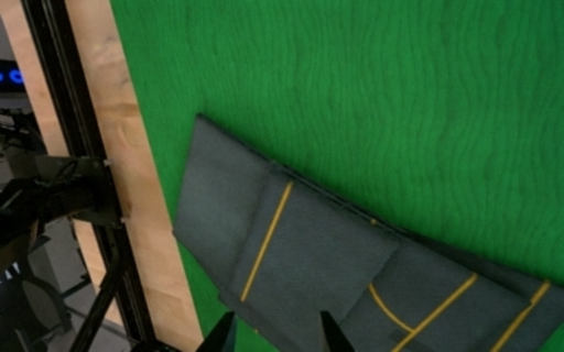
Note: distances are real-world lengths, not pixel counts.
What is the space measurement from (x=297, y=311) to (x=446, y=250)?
103 millimetres

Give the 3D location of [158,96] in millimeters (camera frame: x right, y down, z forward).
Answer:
(-106, -68, 211)

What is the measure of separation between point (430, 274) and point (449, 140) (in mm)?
75

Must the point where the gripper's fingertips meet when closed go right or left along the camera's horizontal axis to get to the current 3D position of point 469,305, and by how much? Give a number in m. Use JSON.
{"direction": "right", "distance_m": 0.106}

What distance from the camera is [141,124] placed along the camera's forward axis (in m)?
0.367

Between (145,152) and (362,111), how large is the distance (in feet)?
1.141

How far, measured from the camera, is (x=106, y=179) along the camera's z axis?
0.403 m

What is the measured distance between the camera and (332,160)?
0.533 ft

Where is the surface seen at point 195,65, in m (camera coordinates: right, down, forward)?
(-0.065, -0.084, 0.186)

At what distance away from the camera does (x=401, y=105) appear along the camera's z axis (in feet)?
0.449

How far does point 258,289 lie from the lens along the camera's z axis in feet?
0.601

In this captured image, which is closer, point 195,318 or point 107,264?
point 195,318

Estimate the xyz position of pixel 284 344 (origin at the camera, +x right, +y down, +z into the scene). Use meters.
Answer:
(0.002, 0.137, 0.199)

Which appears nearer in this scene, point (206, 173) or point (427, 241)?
point (427, 241)

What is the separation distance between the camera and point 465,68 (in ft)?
0.398

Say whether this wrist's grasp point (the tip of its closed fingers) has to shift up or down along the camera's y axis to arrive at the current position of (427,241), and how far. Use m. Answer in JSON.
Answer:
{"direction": "up", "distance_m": 0.022}

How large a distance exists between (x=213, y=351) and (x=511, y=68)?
0.173 m

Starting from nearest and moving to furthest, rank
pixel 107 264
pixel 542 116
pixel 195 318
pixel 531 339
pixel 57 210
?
pixel 542 116 → pixel 531 339 → pixel 57 210 → pixel 195 318 → pixel 107 264

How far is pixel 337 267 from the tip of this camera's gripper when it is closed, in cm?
5.1

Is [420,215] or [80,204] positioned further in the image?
[80,204]

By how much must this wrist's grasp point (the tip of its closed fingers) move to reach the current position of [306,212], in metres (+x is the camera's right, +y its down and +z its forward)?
(0.017, -0.039, 0.036)

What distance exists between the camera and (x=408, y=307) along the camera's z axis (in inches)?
5.88

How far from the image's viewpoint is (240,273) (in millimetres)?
187

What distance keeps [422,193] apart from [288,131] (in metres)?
0.092

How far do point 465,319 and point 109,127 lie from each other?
1.609 ft

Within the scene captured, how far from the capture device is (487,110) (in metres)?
0.122

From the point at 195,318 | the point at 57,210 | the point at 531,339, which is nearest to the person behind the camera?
the point at 531,339
